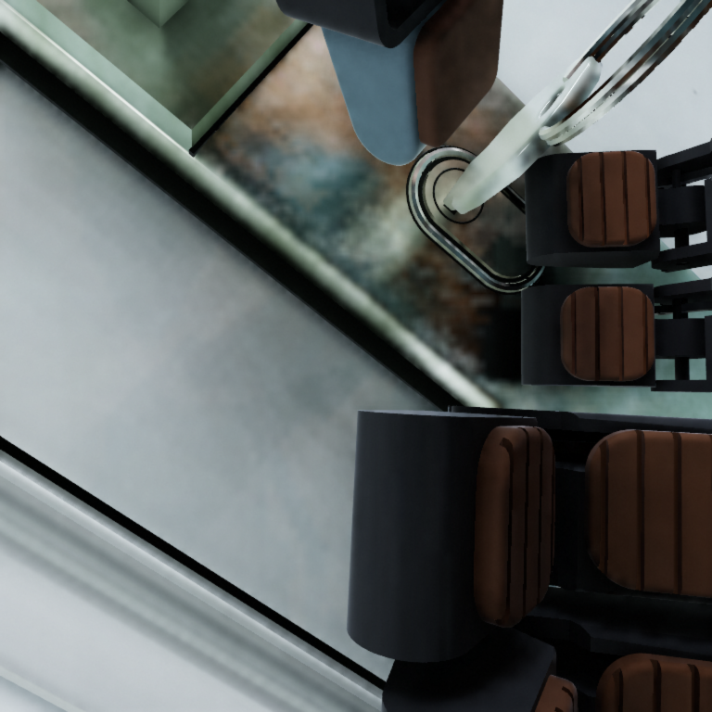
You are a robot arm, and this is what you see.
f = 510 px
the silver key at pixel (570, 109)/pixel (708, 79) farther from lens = pixel (708, 79)
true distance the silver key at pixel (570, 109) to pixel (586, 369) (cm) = 4.5
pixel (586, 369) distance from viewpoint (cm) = 9.5
